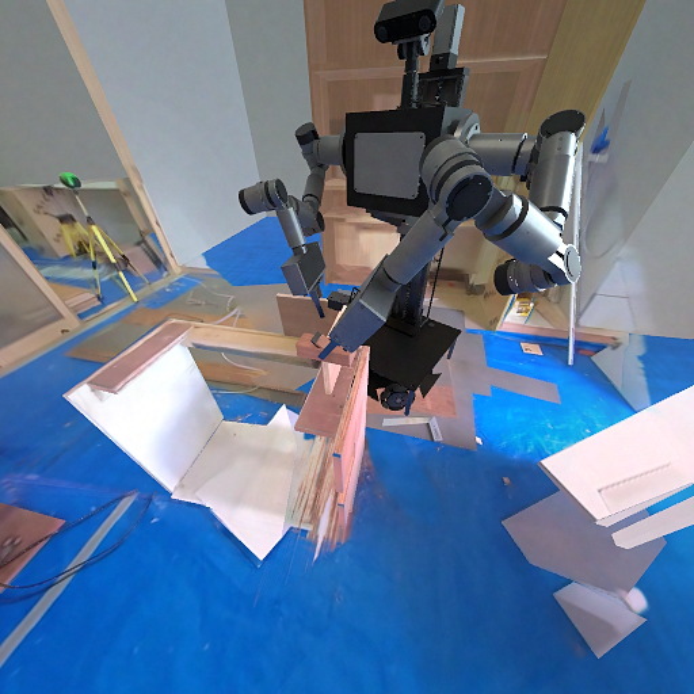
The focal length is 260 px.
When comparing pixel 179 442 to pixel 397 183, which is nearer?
pixel 397 183

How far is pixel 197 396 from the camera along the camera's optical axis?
110.1cm

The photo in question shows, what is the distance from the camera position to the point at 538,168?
487mm

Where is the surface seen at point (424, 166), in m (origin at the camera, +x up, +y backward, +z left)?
(0.216, -0.305, -0.093)

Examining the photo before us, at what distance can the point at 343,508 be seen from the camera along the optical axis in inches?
27.79

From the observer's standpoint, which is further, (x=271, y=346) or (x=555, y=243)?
(x=271, y=346)

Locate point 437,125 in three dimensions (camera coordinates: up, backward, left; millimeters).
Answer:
(513, -593, -209)

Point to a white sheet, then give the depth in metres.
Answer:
(256, 483), 1.018 metres

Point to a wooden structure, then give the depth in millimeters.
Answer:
(159, 391), 910 millimeters

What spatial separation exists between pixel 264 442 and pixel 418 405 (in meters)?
0.777

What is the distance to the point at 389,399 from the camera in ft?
4.040

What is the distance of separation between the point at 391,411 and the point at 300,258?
96.0cm

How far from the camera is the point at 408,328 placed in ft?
4.180

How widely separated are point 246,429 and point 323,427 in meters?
0.812

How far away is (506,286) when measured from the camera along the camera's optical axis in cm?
48.1

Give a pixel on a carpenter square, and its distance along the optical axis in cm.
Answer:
(433, 423), 124.1 cm

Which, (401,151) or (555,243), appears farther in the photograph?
(401,151)

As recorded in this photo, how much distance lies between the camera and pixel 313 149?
34.76 inches

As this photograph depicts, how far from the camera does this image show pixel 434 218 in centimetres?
28.3

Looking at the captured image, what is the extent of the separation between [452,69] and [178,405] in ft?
4.629
